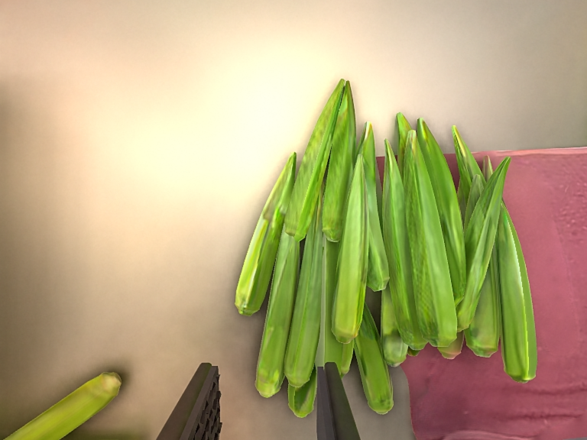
depth reading for pixel [416, 192] (cm): 23
the okra pod near [56, 417] z distance from camera (cm): 23
pixel [178, 30] observed depth (cm): 27
sensor-to-pixel [380, 272] distance (cm): 23
measured depth of pixel [236, 233] (cm): 27
pixel [115, 341] distance from lens (cm): 26
